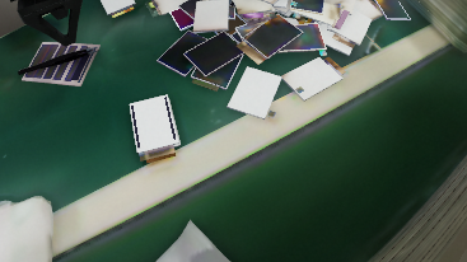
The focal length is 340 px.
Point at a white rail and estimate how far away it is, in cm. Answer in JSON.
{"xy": [180, 168], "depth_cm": 33.5}
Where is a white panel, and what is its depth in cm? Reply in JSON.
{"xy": [218, 14], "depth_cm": 43.3}
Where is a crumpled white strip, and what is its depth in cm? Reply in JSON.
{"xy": [3, 238], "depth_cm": 26.5}
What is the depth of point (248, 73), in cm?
40.1
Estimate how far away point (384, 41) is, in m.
0.453
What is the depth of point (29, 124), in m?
0.352
